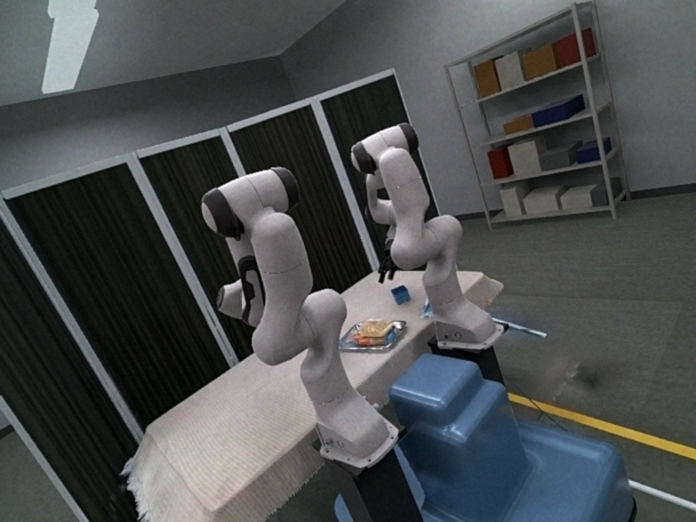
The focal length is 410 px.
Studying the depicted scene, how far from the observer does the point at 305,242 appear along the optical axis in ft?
7.835

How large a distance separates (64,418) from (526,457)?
1.600 m

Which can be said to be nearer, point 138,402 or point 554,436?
point 554,436

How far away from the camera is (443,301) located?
127.1cm

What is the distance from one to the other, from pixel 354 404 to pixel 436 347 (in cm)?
42.4

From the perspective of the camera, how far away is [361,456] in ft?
3.176

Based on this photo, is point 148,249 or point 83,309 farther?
point 148,249

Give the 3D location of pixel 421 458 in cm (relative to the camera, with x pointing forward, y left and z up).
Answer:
(115.6, -21.0, -56.0)

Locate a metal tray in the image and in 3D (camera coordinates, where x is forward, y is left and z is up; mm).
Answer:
(343,343), at (1589, 19, -324)

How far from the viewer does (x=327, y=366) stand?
99.0cm

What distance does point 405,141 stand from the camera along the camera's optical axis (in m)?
1.249

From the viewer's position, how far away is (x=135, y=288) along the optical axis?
1837 millimetres

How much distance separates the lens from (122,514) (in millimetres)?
1601

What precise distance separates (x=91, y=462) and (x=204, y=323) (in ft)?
2.320

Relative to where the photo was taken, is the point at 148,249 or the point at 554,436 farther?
the point at 148,249

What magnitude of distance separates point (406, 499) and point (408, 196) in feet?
2.799

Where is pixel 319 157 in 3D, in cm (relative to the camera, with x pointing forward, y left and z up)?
(236.2, 16.6, 60.2)

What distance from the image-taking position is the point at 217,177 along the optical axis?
210.2 cm
